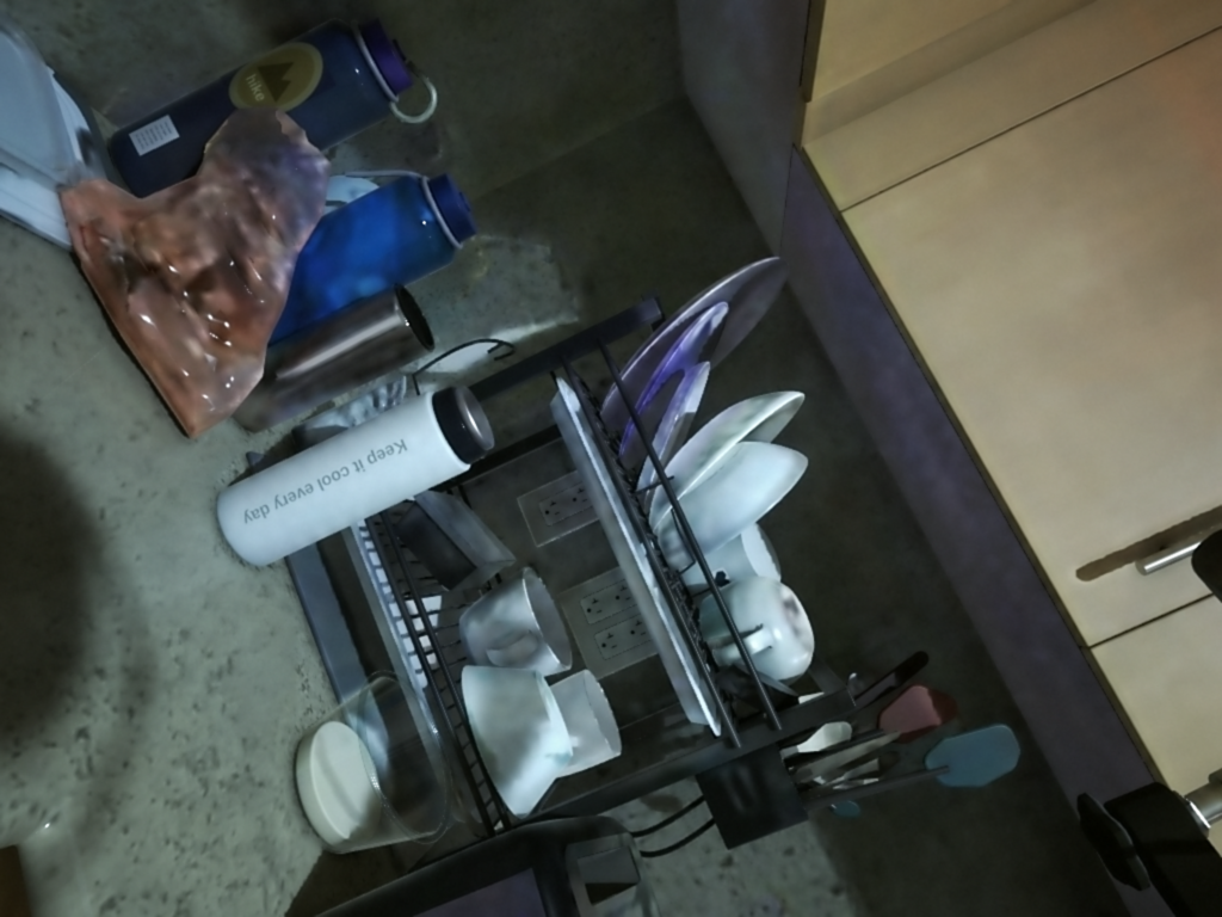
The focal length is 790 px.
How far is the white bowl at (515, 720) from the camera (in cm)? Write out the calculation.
Real size ≈ 11.8 cm
Edge pixels: (494, 667), (544, 792)
Apparent size = sqrt((544 - 494)^2 + (792 - 667)^2) = 135 px
Distance from the camera = focal length * real size / apparent size = 790 * 11.8 / 135 = 69.1 cm
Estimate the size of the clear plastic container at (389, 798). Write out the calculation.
Real size ≈ 11.4 cm
Edge pixels: (360, 690), (379, 846)
Apparent size = sqrt((379 - 360)^2 + (846 - 690)^2) = 157 px
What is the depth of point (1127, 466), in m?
0.644
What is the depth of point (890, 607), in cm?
93.6
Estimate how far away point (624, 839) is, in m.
0.621
